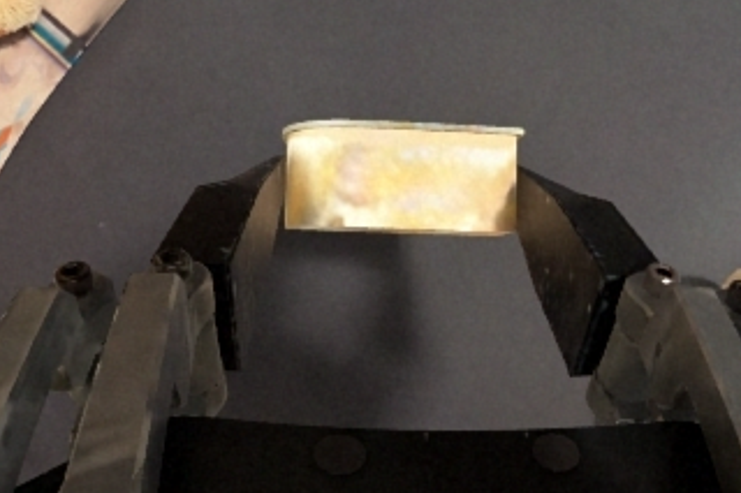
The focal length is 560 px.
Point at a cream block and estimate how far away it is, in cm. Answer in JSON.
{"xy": [473, 197], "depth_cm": 12.3}
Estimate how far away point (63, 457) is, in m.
0.208
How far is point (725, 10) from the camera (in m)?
0.228
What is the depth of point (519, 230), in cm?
12.0
